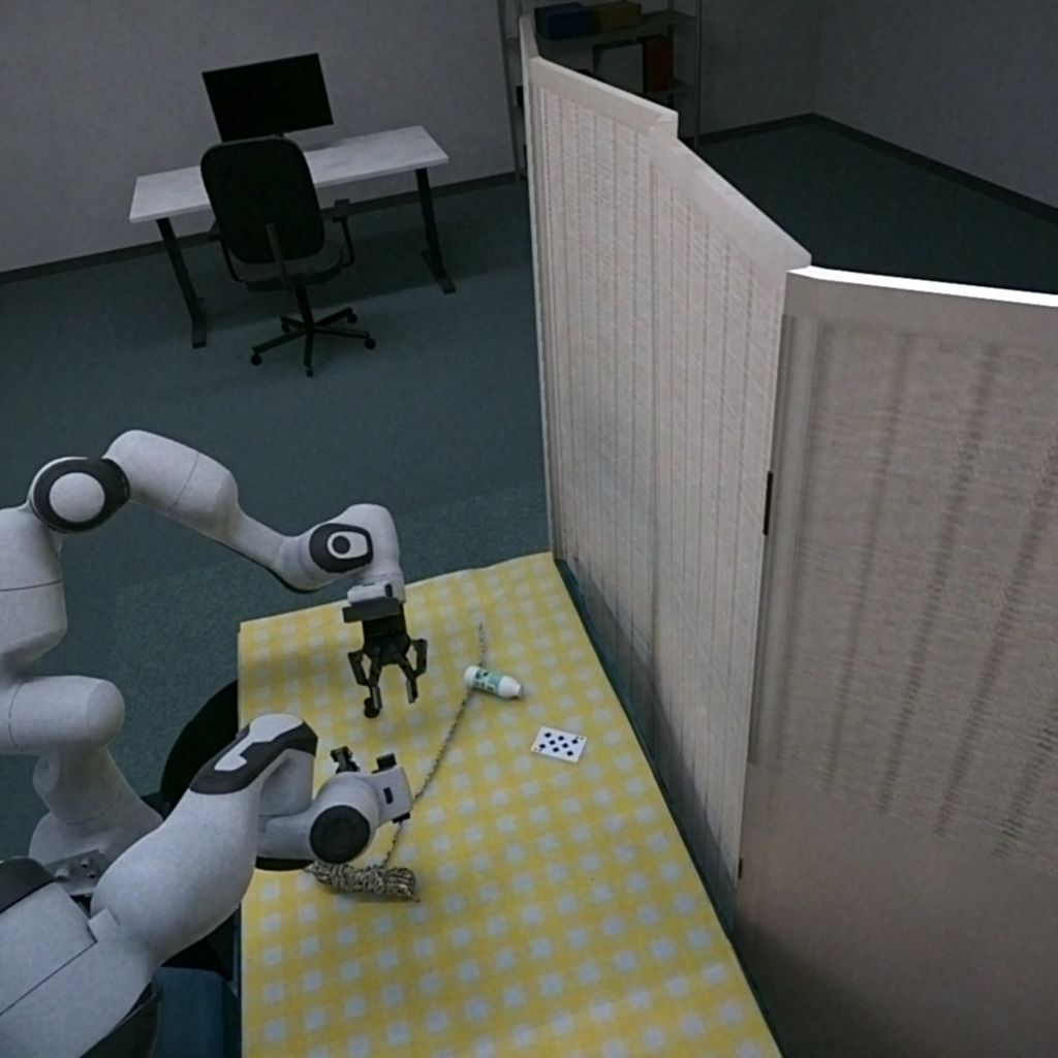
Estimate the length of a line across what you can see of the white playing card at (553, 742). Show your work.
Physical size: about 8.5 cm
Edges: (536, 738), (581, 750)
Apparent size = sqrt((581 - 536)^2 + (750 - 738)^2) = 47 px
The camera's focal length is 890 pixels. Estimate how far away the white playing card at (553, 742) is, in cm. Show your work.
Distance = focal length * physical size / apparent size = 890 * 8.5 / 47 = 161.0 cm
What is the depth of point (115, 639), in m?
3.048
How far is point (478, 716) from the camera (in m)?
1.658
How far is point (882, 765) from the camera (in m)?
1.004
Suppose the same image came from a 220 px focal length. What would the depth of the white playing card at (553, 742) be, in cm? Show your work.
Distance = focal length * physical size / apparent size = 220 * 8.5 / 47 = 39.8 cm
